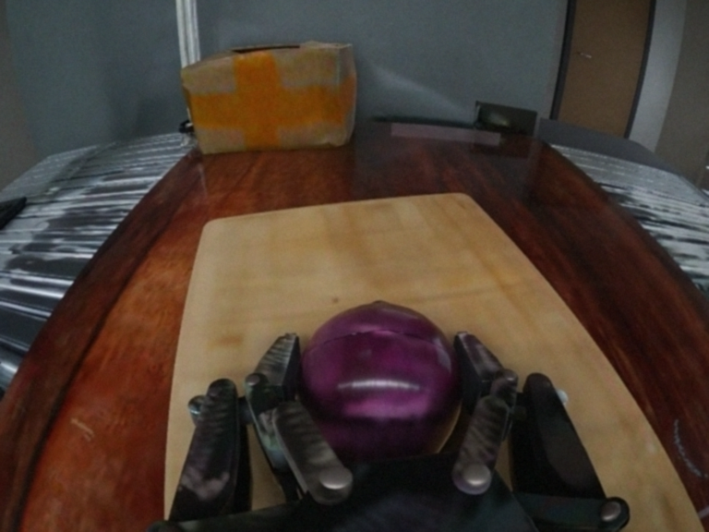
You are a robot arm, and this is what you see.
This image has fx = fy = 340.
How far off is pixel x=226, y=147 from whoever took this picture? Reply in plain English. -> Maybe 43.1 cm.
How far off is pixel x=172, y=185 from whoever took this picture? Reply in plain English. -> Maybe 36.3 cm.
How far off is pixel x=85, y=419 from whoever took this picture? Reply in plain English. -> Maybe 13.8 cm.
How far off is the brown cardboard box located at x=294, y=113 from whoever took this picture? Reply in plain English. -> Maybe 39.8 cm.
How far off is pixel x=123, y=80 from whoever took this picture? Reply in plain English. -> Maybe 50.3 cm.
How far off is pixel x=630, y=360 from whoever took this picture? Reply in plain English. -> Maybe 17.2 cm.
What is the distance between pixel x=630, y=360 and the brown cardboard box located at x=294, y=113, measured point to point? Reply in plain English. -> About 43.4 cm apart.
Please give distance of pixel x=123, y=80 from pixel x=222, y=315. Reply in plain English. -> Straight line: 64.5 cm.
